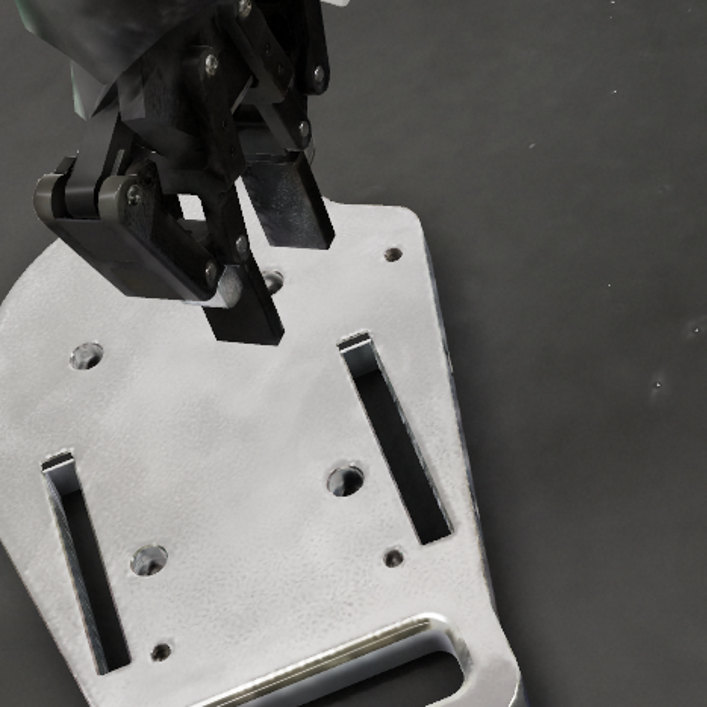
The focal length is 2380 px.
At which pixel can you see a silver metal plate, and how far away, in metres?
[277,603], 0.768 metres

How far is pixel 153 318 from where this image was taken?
0.86 m

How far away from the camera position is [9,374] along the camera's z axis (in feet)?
2.83

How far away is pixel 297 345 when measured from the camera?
0.84m

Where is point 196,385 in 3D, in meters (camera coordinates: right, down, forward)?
(-0.055, 0.011, 0.838)

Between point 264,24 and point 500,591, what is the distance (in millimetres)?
209

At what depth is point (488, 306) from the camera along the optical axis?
0.86 metres

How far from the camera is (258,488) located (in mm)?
801

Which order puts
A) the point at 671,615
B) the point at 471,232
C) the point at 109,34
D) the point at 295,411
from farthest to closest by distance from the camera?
the point at 471,232, the point at 295,411, the point at 671,615, the point at 109,34

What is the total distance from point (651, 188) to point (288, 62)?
22.3 centimetres

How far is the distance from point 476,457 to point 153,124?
219 millimetres

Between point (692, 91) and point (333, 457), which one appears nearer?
point (333, 457)

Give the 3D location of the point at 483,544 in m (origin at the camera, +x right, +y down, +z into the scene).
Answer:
(0.042, 0.062, 0.782)

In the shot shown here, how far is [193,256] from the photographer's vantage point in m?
0.66

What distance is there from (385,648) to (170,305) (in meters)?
0.18

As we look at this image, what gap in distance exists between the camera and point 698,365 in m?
0.81

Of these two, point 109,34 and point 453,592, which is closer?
point 109,34

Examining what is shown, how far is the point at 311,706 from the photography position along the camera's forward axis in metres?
0.76
